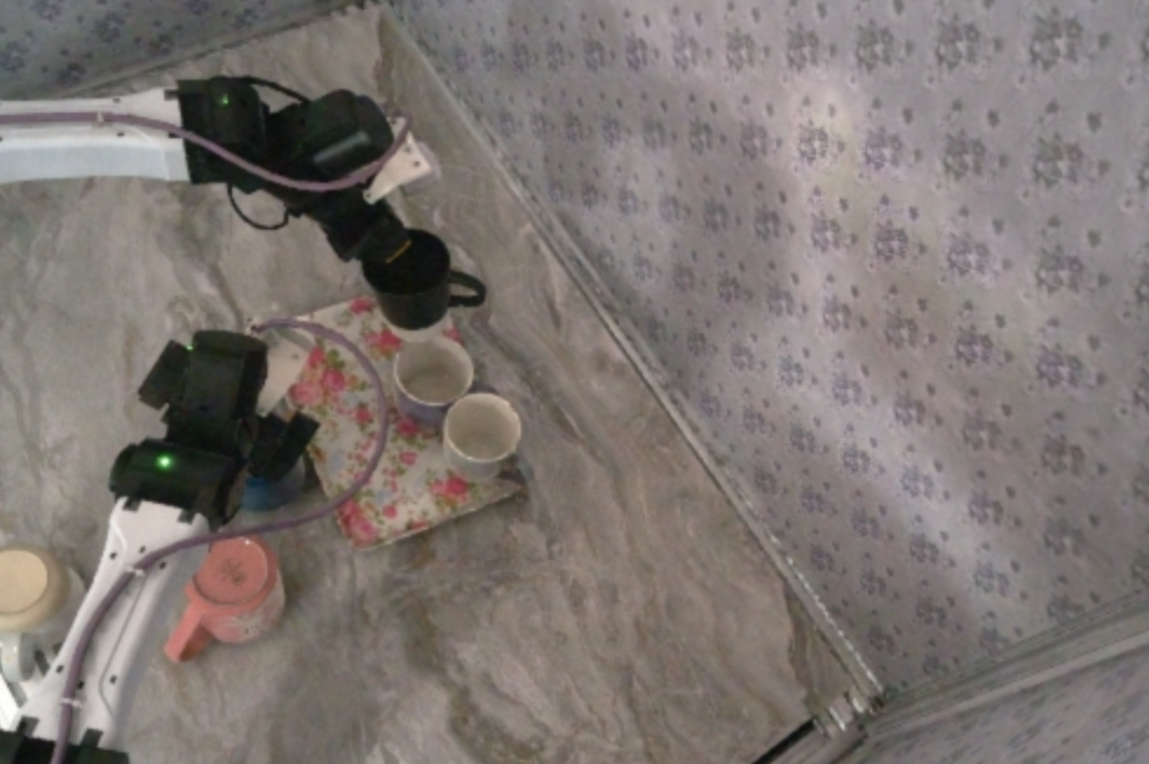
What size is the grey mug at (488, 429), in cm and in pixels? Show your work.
Actual size: about 9.6 cm
Edges: (488, 393), (488, 480)
Size in pixels = 480 - 393 = 87 px
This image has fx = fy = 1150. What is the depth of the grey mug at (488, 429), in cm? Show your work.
Distance = focal length * actual size / size in pixels = 1150 * 9.6 / 87 = 126.9 cm
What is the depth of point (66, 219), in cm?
133.0
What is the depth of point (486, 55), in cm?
146.0
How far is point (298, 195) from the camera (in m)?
1.038
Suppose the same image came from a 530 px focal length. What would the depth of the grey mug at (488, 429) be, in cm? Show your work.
Distance = focal length * actual size / size in pixels = 530 * 9.6 / 87 = 58.5 cm
